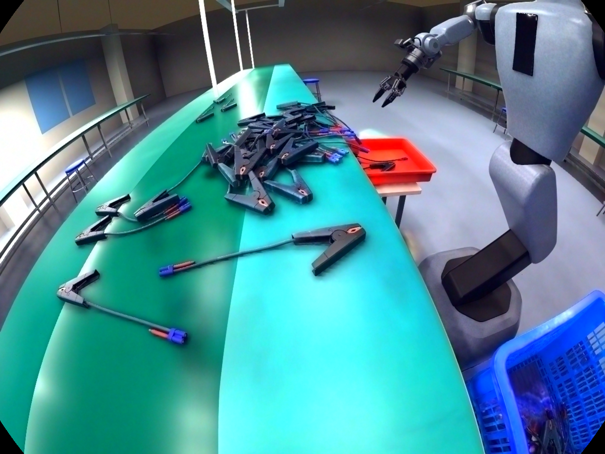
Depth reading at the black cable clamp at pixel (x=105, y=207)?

approx. 21.8 inches

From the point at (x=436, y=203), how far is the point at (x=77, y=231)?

approx. 81.1 inches

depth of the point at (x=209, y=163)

approx. 28.2 inches

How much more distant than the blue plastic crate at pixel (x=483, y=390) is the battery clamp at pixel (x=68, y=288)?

approx. 1.9 inches

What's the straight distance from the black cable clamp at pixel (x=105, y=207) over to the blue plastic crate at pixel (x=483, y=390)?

approx. 39.2 inches

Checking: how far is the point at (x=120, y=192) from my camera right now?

approx. 26.0 inches

